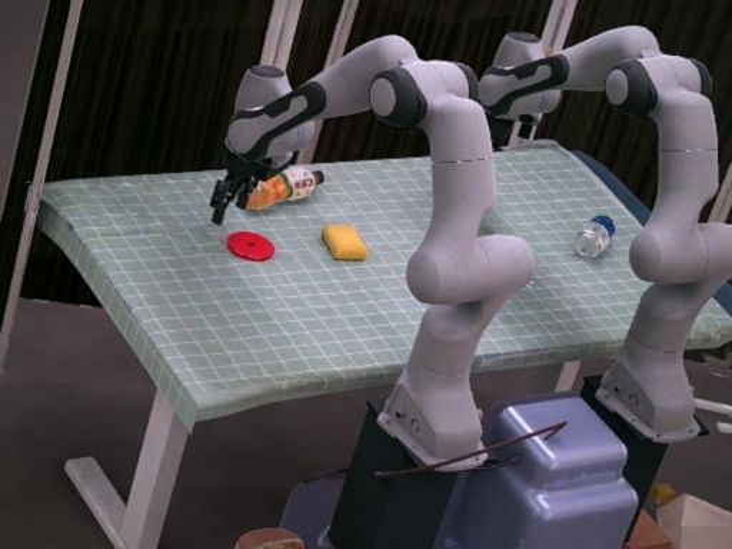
Could you estimate how far the yellow sponge @ (339,245) is from the camera? (in meters) A rough figure will do. Leave out the unit.
4.5
Could you estimate how far the red round disc @ (255,246) is from the camera? (in meters) A rough figure will do. Leave out the unit.
4.5
Could you estimate how far the point at (468,23) is from the camera? (in meters) A rough figure will do. Leave out the unit.
5.2
Could you estimate how far the point at (638,286) is from the camera? (in meters) A rough figure will do. Leave out the unit.
4.8
Could you estimate how far the point at (373,93) is from the camera? (in meters) A rough figure will do. Leave out the unit.
3.9
